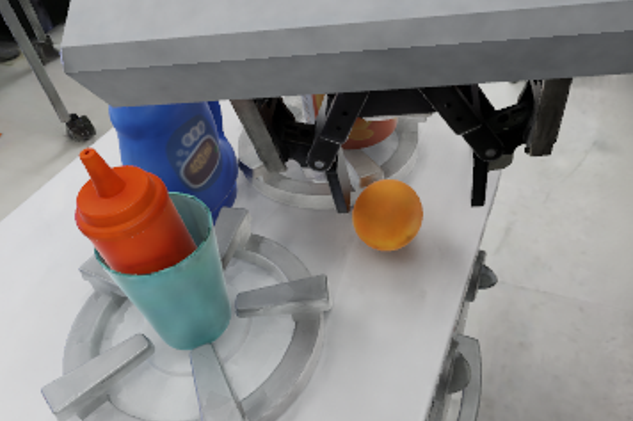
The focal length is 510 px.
Q1. For the ketchup bottle at pixel 111,217 and the orange fruit, whose distance to the camera is larger?
A1. The orange fruit

Q2. What gripper opening do I need for the orange fruit?
A2. About 4.0 cm

Q3. How distant is the teal cup at pixel 182,304 from the orange fruit at pixel 400,212?
A3. About 12.3 cm

